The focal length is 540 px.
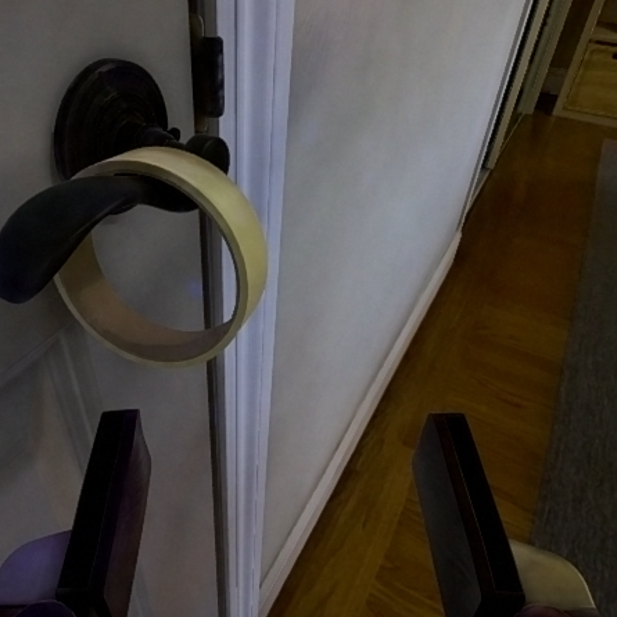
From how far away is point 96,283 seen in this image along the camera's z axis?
0.758ft

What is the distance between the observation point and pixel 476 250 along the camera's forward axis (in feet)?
6.265

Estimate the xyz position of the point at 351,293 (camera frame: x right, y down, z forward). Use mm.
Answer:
(56, -20, 733)

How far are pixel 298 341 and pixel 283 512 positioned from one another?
14.10 inches

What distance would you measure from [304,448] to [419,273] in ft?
2.119

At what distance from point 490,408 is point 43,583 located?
1.373m

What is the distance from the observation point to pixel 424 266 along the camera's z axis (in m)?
1.358

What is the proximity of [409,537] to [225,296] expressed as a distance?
0.880 meters

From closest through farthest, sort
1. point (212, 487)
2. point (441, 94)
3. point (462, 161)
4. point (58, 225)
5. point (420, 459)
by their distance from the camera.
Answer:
point (420, 459)
point (58, 225)
point (212, 487)
point (441, 94)
point (462, 161)

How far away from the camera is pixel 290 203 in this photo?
43.2 centimetres

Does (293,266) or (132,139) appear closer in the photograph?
(132,139)

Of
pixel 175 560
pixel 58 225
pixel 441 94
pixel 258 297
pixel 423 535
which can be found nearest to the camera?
pixel 58 225

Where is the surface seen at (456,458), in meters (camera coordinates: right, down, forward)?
(0.028, 0.029, 0.106)

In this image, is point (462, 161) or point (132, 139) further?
point (462, 161)

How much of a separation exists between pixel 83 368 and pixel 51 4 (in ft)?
0.536

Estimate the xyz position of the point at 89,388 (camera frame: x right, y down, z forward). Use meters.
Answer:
(-0.117, 0.043, 0.278)

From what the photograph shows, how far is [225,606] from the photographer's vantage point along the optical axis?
69.0cm

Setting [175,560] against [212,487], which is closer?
[175,560]

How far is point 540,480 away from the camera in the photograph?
1207mm

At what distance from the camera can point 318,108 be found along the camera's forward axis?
0.420 m

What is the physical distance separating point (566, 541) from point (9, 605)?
1222mm

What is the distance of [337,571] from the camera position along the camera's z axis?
100.4 centimetres

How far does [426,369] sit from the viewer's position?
1.439m
